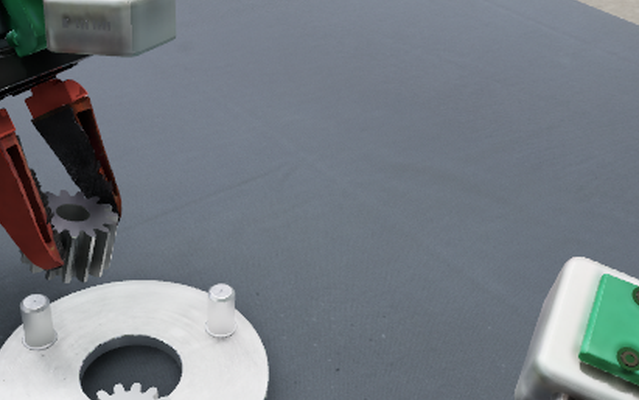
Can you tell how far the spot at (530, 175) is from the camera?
I'd estimate 62.0 cm.
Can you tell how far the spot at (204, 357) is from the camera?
I'd estimate 44.0 cm.
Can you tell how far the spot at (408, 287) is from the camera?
I'd estimate 50.9 cm.
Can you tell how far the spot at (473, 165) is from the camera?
I'd estimate 62.5 cm.
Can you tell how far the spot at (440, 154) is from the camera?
I'd estimate 63.4 cm.
